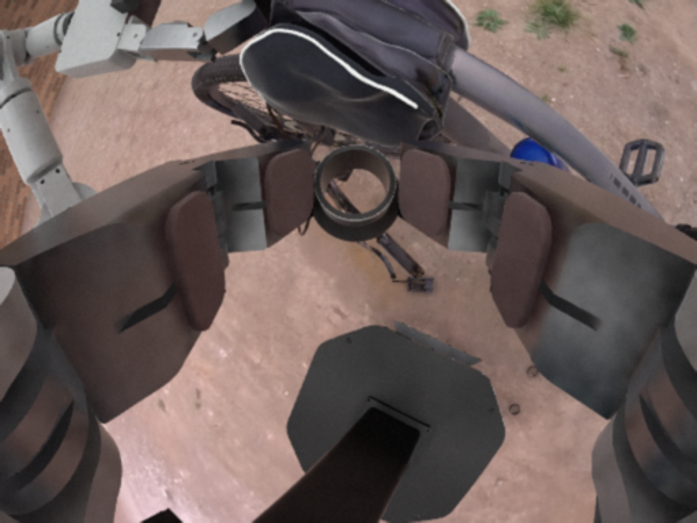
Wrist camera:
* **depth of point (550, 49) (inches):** 32.3
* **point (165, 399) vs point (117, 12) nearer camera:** point (117, 12)
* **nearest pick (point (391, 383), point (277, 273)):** point (391, 383)
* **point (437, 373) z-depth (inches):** 27.1
